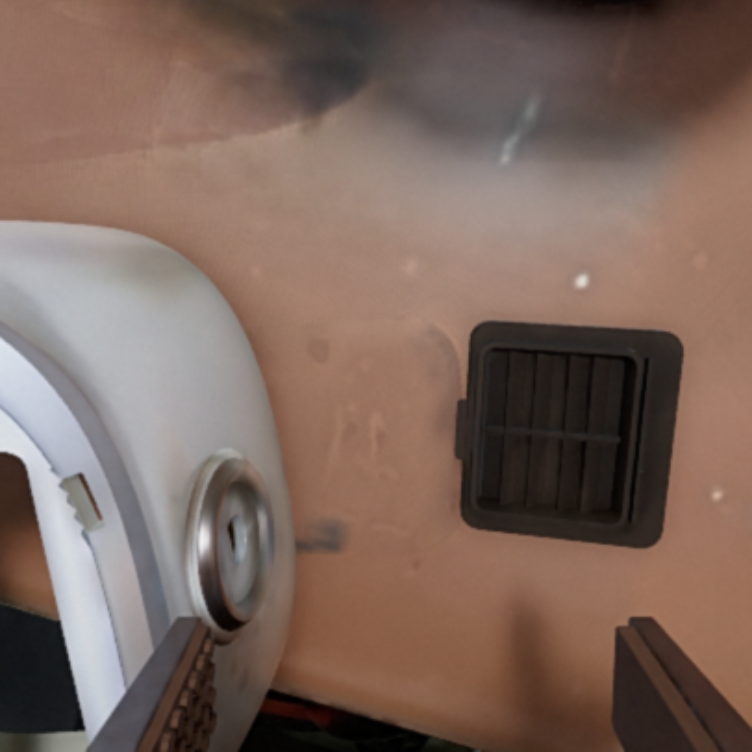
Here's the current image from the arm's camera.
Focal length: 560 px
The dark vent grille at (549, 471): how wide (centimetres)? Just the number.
7.6
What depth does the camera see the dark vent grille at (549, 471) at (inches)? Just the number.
8.0
